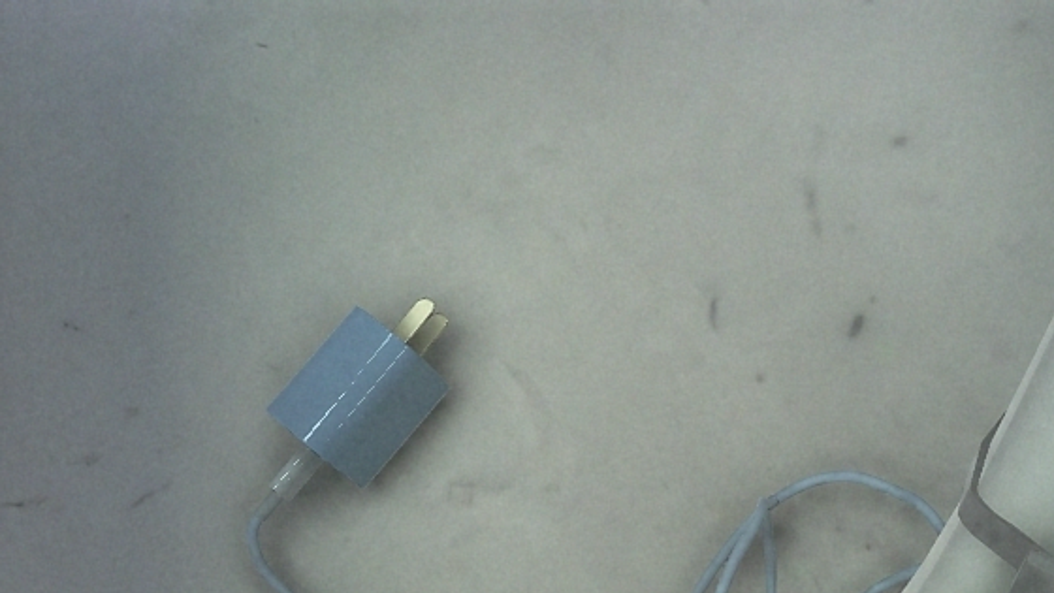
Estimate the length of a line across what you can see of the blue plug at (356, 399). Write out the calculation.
Real size ≈ 5.8 cm
Opposite edges: (312, 451), (434, 309)
Size in the image = sqrt((434 - 312)^2 + (451 - 309)^2) = 187 px
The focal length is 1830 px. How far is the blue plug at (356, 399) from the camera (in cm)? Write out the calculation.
Distance from the camera = focal length * real size / size in the image = 1830 * 5.8 / 187 = 56.8 cm
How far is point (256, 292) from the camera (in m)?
0.598
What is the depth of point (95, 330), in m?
0.598
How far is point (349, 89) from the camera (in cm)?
61.1
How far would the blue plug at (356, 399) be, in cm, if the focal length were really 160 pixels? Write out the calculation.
Distance from the camera = focal length * real size / size in the image = 160 * 5.8 / 187 = 5.0 cm
